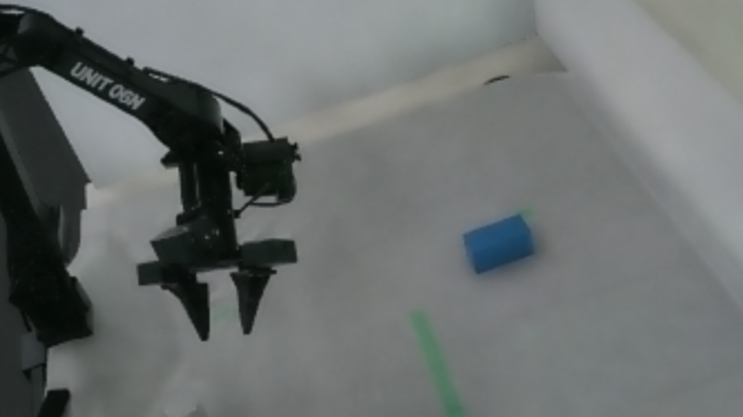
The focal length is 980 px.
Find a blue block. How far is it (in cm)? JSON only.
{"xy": [500, 248], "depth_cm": 124.5}
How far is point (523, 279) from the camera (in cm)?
124.1
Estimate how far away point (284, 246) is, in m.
1.079
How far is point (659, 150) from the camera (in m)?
1.276
